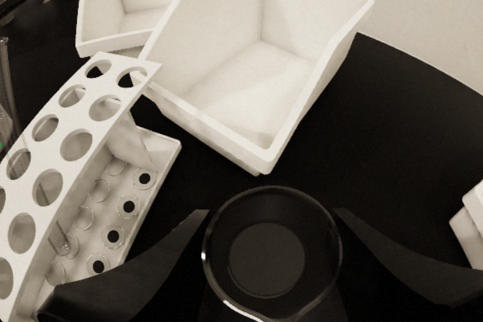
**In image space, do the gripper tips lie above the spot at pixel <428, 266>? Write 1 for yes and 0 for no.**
1

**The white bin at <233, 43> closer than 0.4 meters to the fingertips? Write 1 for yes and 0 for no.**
1

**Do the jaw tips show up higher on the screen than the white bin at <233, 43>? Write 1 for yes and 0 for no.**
0

